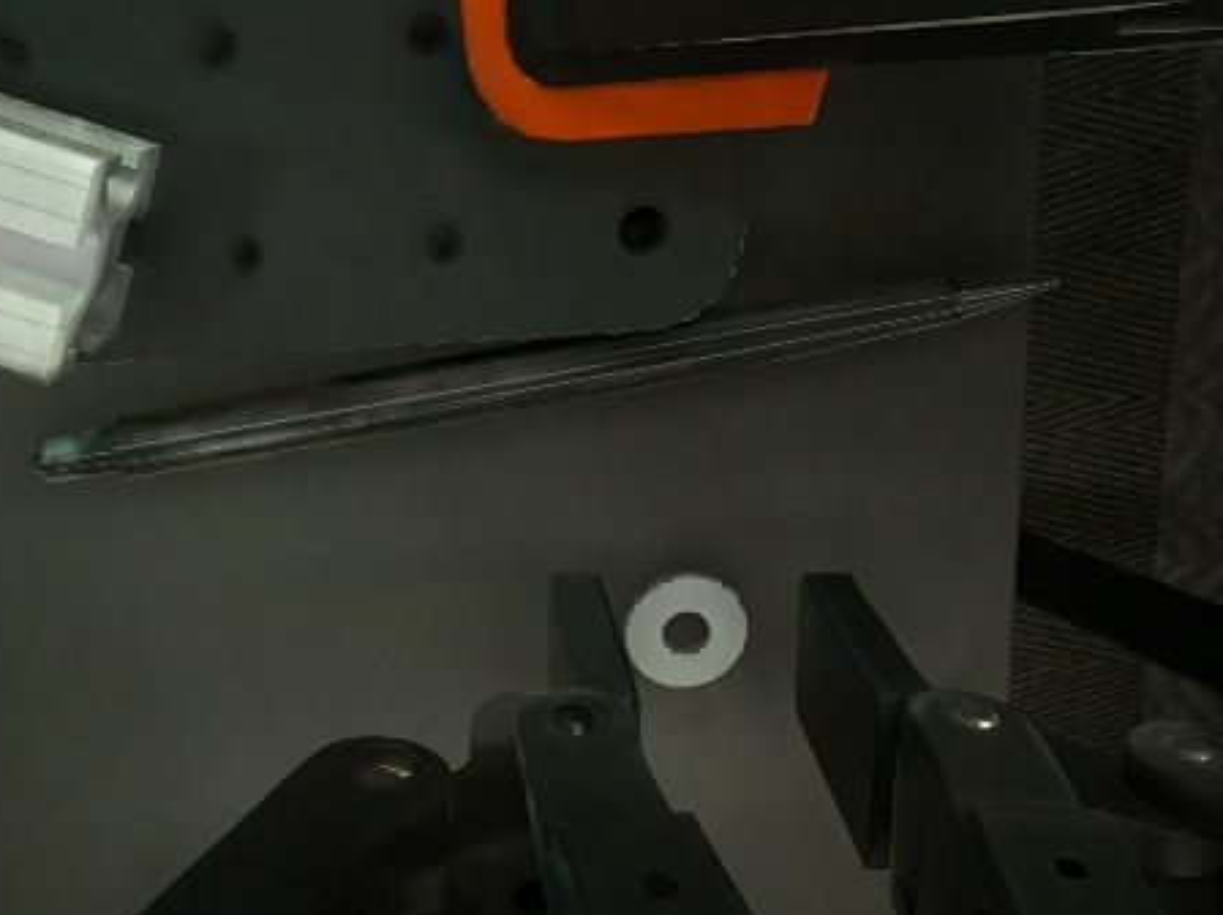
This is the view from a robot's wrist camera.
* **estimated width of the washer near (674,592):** 2 centimetres.
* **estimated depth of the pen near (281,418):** 16 centimetres.
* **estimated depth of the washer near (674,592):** 18 centimetres.
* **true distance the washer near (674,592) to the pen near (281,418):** 6 centimetres.
